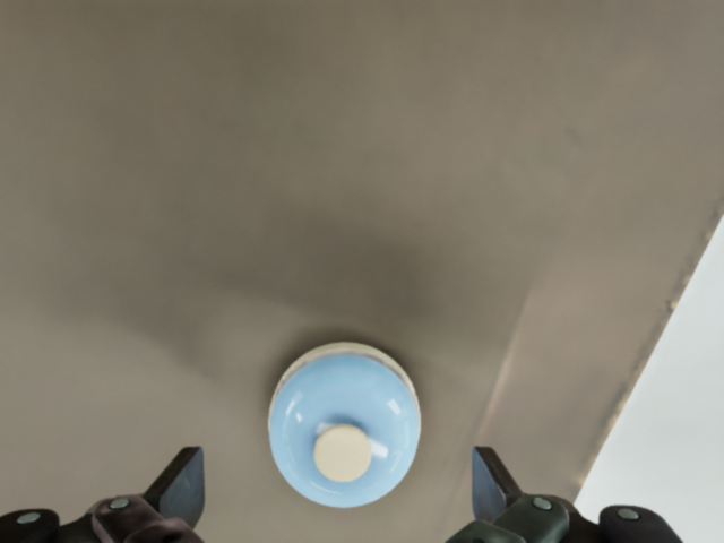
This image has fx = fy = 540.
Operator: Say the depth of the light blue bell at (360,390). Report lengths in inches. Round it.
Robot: 8 in
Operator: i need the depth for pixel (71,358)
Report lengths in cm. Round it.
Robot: 24 cm
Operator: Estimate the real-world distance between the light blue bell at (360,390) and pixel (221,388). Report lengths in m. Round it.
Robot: 0.07 m
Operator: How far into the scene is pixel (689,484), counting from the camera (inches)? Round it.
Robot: 10 in
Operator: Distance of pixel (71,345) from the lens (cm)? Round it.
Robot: 24 cm
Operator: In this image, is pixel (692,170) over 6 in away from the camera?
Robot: yes
